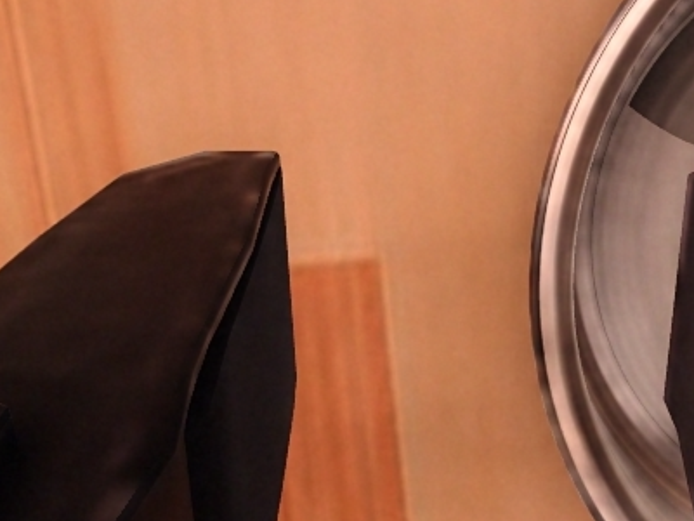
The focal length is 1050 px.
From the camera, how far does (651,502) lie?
0.12 meters

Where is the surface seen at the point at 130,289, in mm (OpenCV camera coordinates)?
(-12, 2, 62)

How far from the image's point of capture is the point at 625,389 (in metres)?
0.14

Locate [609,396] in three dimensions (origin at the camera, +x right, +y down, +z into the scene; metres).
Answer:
(0.034, 0.018, 0.134)

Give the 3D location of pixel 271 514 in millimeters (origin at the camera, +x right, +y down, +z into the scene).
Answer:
(-5, 18, 74)

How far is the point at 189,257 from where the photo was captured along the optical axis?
65mm

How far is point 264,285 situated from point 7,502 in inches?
1.10

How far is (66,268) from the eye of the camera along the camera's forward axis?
6.4 cm

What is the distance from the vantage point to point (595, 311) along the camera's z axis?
133 mm

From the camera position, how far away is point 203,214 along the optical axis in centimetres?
7.1

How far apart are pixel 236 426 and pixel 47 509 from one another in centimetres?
1.8

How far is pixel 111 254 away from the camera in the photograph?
6.6cm

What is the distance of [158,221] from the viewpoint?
7.0 cm

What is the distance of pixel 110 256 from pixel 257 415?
1.4 centimetres

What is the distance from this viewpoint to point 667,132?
0.420 feet
